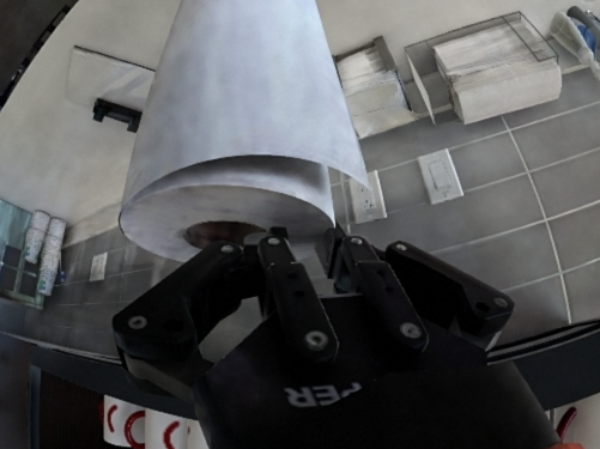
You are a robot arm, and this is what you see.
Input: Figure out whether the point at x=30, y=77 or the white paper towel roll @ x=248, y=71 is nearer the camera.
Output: the white paper towel roll @ x=248, y=71
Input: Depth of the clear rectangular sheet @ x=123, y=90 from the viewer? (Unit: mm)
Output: about 634 mm
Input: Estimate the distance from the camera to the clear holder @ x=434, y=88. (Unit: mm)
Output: about 546 mm
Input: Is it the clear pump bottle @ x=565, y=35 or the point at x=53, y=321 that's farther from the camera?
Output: the point at x=53, y=321
